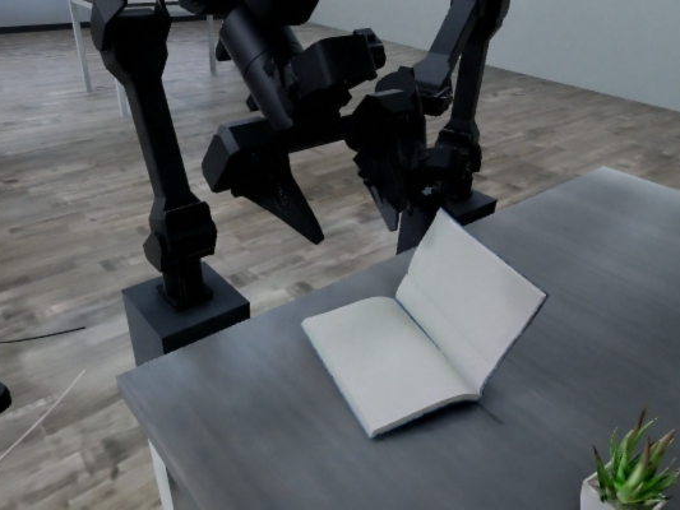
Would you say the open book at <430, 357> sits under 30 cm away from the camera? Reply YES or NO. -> NO
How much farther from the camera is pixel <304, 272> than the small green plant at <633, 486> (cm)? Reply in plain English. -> 178.0 cm.
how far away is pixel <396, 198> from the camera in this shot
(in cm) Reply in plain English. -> It's about 45.0 cm away.
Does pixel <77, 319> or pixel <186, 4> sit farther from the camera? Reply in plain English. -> pixel <77, 319>
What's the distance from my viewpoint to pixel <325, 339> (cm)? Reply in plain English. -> Its depth is about 71.2 cm.
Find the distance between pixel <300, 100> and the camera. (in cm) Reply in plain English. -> It's 40.3 cm away.
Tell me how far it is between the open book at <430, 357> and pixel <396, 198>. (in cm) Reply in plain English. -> About 29.5 cm, straight-line.
